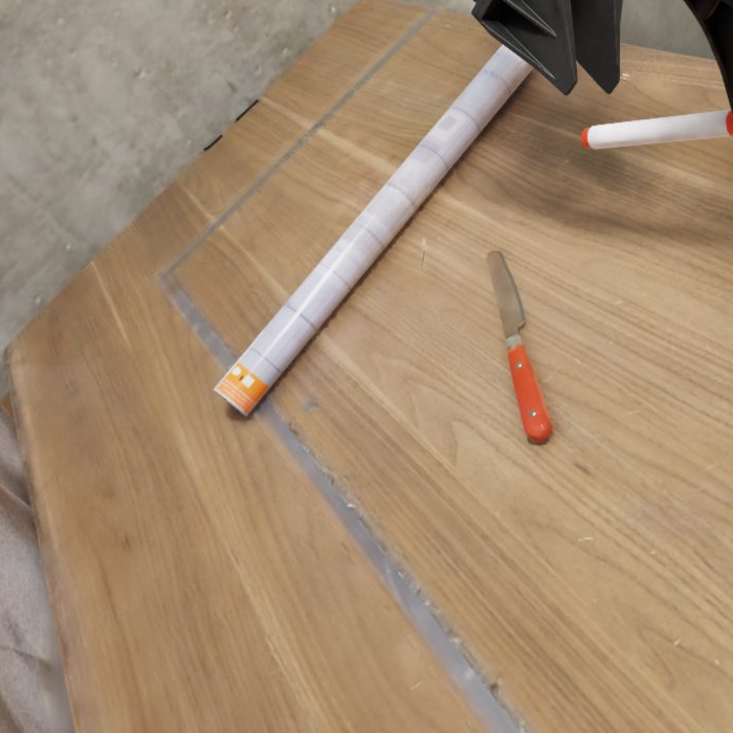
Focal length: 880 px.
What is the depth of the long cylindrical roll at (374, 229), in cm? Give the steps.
Real span: about 3.8 cm
Endpoints: (358, 215), (389, 242)
Apparent span = sqrt((389 - 358)^2 + (242 - 215)^2) = 41 px
Depth = focal length * real span / apparent span = 880 * 3.8 / 41 = 81.6 cm
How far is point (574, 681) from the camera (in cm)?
47.1
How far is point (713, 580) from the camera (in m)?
0.461
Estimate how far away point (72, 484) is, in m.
0.913
